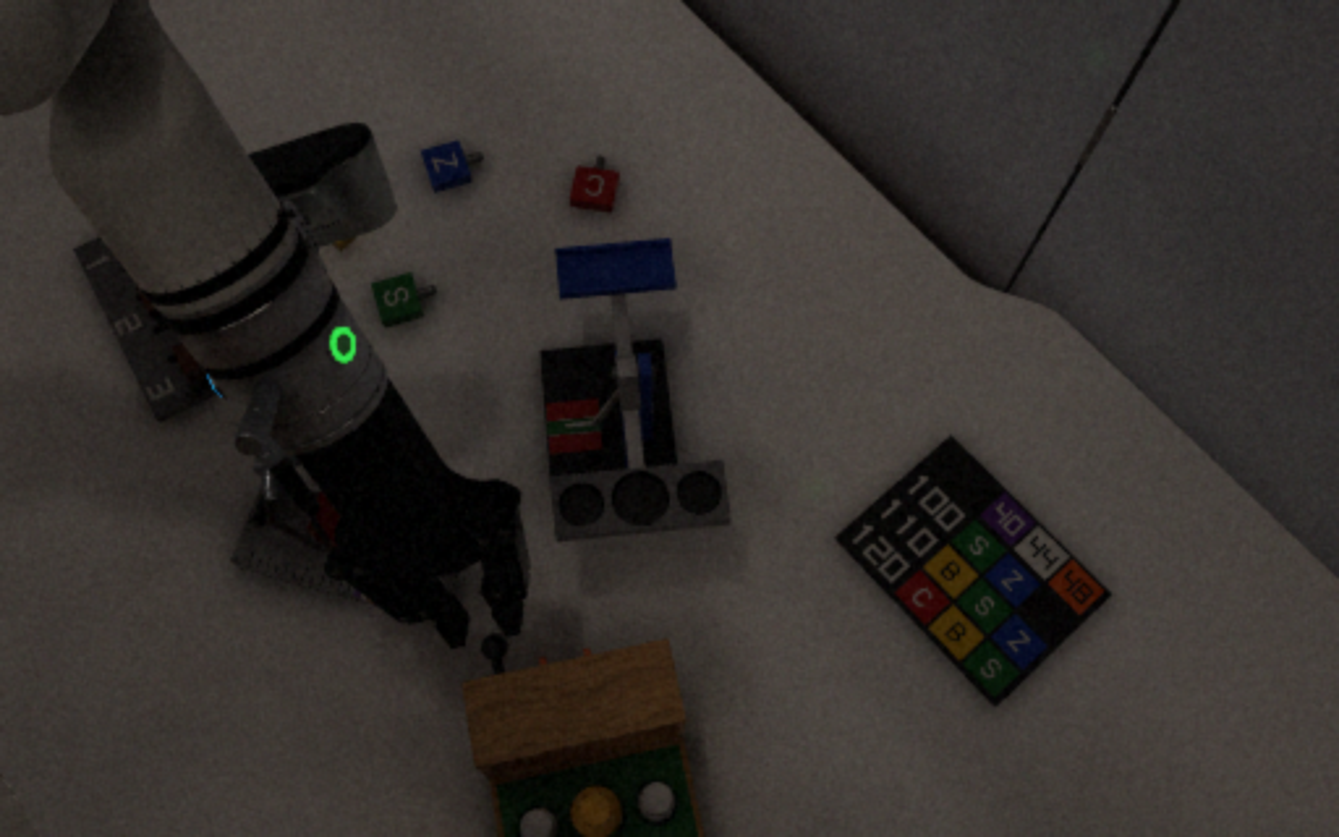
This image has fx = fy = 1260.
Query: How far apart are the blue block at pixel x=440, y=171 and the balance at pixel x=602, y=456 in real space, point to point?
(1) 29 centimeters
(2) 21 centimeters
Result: 2
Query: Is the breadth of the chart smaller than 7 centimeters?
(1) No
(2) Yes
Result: 1
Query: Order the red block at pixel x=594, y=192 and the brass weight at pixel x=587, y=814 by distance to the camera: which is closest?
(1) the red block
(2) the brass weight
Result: 2
